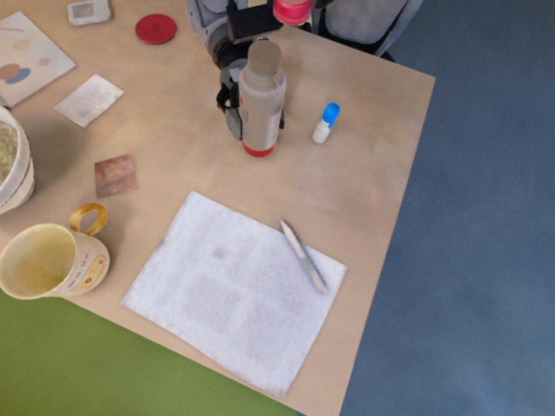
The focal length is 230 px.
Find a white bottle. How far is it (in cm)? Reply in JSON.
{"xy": [270, 84], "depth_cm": 28.3}
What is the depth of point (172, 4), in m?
0.562
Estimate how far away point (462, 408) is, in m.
0.969
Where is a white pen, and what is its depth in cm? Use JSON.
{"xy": [285, 230], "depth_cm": 39.4}
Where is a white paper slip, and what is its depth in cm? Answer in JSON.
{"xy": [95, 95], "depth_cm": 47.2}
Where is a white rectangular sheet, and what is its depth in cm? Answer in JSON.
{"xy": [208, 250], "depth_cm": 39.0}
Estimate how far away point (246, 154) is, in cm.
44.9
